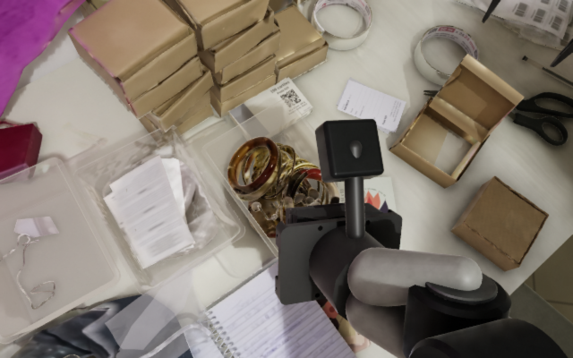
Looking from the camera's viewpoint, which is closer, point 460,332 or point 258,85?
point 460,332

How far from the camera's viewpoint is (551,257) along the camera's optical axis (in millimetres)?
1343

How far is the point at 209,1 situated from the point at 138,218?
0.232 meters

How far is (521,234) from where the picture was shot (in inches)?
20.42

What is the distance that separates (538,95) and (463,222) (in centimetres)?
22.9

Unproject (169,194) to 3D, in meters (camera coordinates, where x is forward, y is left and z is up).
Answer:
(0.486, 0.122, -0.016)

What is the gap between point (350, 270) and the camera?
308mm

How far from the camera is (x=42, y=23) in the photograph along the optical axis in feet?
1.313

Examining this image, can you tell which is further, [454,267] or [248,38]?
[248,38]

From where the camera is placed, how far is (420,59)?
611 millimetres

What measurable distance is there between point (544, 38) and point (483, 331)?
57.8 cm

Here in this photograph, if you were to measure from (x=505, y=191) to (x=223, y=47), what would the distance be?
353 millimetres

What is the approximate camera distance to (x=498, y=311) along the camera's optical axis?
0.838 ft

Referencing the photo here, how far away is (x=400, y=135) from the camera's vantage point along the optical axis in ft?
1.901

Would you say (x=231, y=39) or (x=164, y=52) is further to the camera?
(x=231, y=39)

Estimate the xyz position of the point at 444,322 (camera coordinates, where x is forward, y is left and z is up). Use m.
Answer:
(0.257, -0.087, -0.079)

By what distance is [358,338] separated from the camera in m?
0.491
